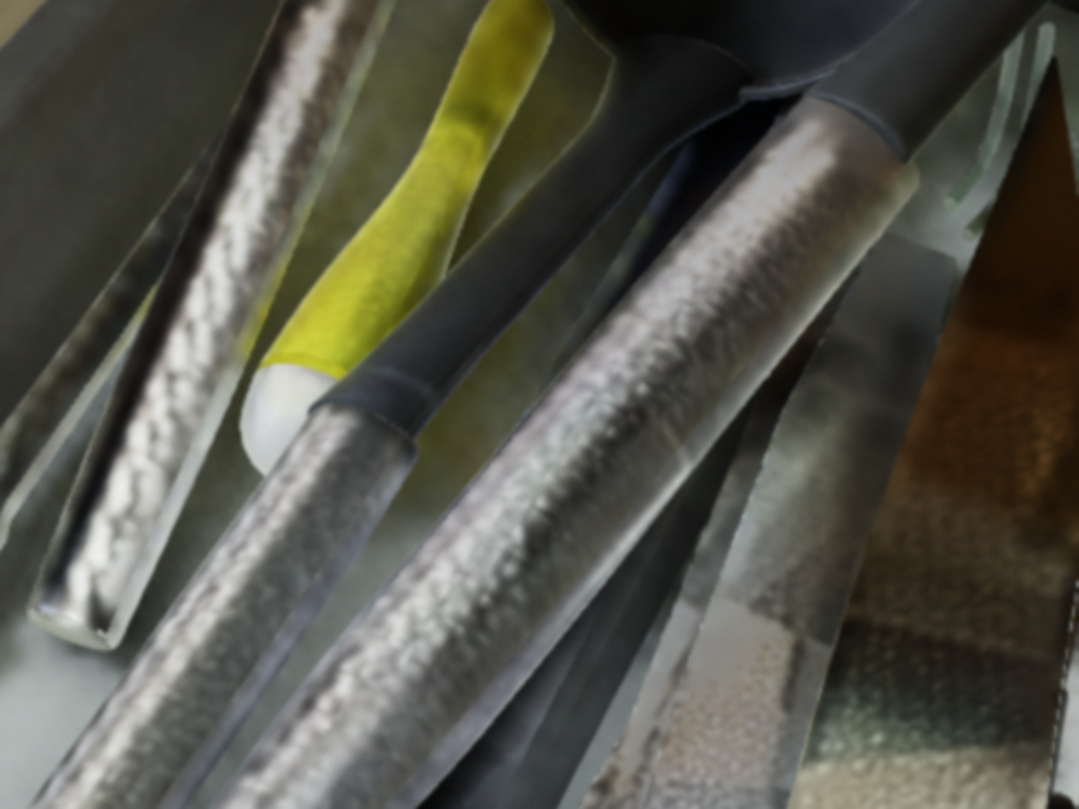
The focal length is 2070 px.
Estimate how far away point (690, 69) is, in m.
0.36
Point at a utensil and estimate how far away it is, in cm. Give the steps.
Pixel: (218, 306)
Endpoints: (170, 254), (274, 299)
Size in the image = √((274 − 170)² + (299 − 254)²) = 113 px
True size ≈ 1.8 cm
Distance from the camera = focal length × true size ÷ size in the image = 2070 × 1.8 ÷ 113 = 33.0 cm
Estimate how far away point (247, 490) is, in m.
0.34
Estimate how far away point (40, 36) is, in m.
0.33
